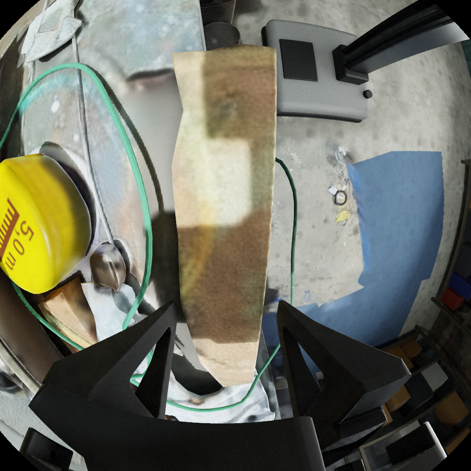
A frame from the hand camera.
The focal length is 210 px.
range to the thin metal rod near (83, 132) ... 8.1 centimeters.
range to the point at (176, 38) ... 6.9 centimeters.
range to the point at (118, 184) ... 9.5 centimeters.
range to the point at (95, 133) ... 8.4 centimeters.
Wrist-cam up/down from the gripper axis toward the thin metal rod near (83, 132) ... Up.
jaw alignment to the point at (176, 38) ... Left: 2.3 centimeters and up: 14.5 centimeters.
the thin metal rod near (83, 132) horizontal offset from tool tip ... Left: 7.4 centimeters.
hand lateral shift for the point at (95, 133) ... Left: 6.7 centimeters.
